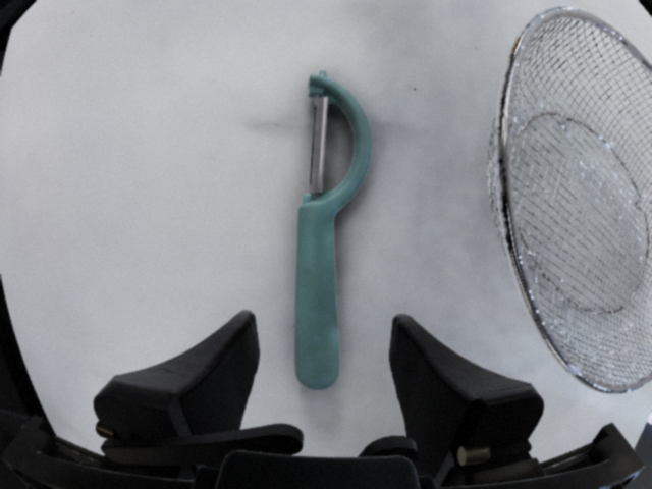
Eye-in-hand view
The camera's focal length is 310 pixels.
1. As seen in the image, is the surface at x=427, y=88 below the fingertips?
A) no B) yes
A) no
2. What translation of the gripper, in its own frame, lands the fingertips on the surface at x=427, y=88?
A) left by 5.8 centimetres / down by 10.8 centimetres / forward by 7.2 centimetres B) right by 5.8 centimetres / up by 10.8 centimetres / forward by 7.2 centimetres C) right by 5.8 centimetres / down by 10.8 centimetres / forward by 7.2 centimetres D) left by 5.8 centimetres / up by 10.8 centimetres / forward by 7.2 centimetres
B) right by 5.8 centimetres / up by 10.8 centimetres / forward by 7.2 centimetres
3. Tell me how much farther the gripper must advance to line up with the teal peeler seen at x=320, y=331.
2.0 centimetres
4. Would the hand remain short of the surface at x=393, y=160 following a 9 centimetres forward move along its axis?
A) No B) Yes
A) No
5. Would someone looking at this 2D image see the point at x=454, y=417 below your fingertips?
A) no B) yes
B) yes
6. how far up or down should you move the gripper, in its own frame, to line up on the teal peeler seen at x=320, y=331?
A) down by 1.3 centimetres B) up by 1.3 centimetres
A) down by 1.3 centimetres
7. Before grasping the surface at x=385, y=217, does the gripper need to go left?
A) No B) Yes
A) No
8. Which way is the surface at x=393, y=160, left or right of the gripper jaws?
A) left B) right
B) right
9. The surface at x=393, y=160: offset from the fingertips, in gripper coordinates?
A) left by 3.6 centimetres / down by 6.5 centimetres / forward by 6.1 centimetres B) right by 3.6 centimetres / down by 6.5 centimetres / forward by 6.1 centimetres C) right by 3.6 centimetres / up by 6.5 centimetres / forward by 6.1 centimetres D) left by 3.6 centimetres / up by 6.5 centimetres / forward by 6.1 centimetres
C) right by 3.6 centimetres / up by 6.5 centimetres / forward by 6.1 centimetres
